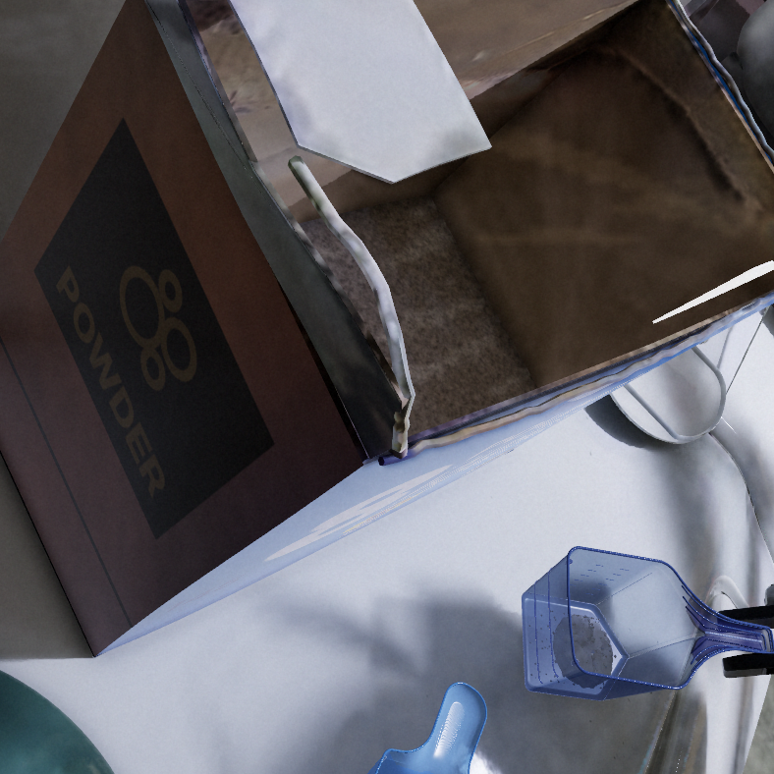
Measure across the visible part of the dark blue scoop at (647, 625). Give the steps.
Actual size ≈ 6.9 cm
Opposite edges: (638, 694), (656, 558)
Size in pixels = √((656 − 638)² + (694 − 558)²) = 137 px
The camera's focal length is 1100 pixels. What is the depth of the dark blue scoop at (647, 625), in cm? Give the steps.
Depth = focal length × actual size ÷ size in pixels = 1100 × 6.9 ÷ 137 = 55.4 cm
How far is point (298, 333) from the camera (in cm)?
31.7
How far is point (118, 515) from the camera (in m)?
0.432
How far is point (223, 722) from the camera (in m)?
0.504
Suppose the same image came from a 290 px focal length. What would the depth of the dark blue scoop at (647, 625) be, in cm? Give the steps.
Depth = focal length × actual size ÷ size in pixels = 290 × 6.9 ÷ 137 = 14.6 cm
